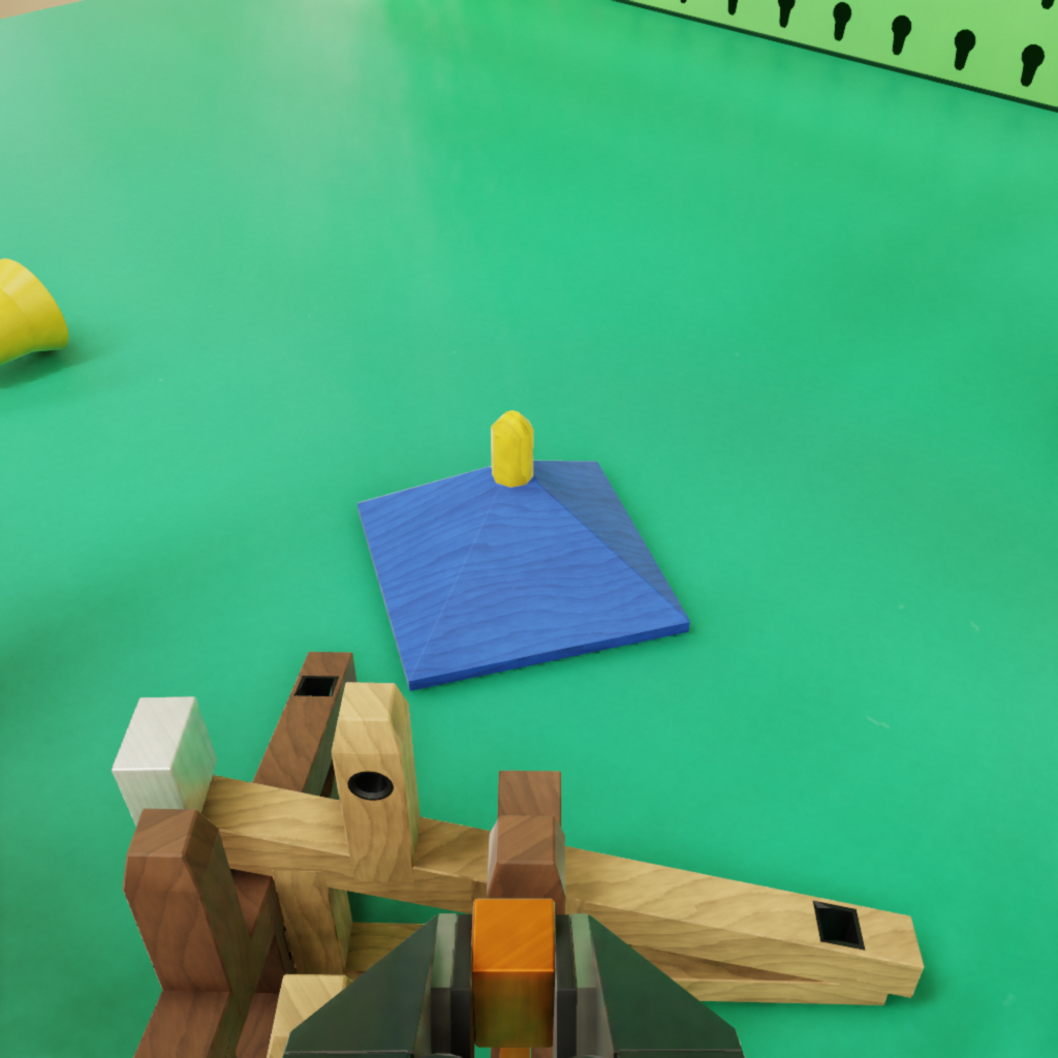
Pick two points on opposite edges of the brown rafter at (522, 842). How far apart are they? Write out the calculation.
Real size ≈ 1.4 cm
Edge pixels: (488, 842), (565, 842)
Size in pixels = 565 - 488 = 77 px
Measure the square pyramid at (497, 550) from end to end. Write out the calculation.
Real size ≈ 9.4 cm
Edge pixels: (379, 584), (627, 513)
Size in pixels = √((627 - 379)² + (584 - 513)²) = 258 px
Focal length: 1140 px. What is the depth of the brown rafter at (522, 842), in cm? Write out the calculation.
Distance = focal length · real size / size in pixels = 1140 · 1.4 / 77 = 20.7 cm
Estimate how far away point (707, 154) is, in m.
0.718
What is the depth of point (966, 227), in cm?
63.4
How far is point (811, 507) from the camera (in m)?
0.438
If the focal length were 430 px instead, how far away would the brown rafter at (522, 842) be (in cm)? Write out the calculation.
Distance = focal length · real size / size in pixels = 430 · 1.4 / 77 = 7.8 cm
